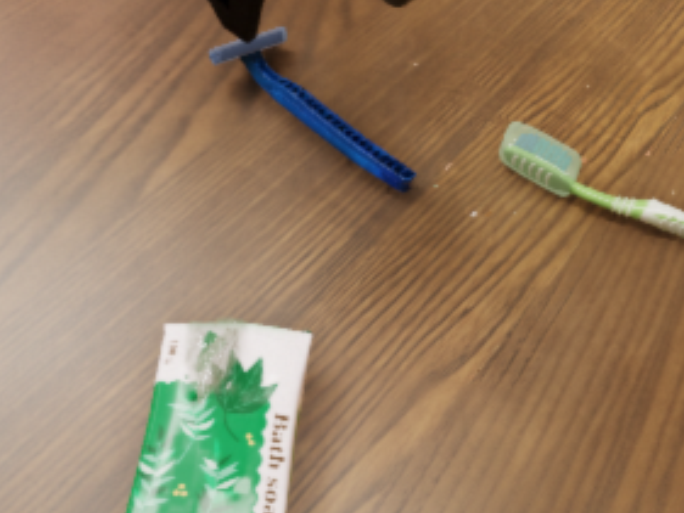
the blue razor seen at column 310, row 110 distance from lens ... 49.8 cm.
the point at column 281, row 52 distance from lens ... 53.5 cm.
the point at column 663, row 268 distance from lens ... 47.0 cm.
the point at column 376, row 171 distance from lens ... 48.2 cm.
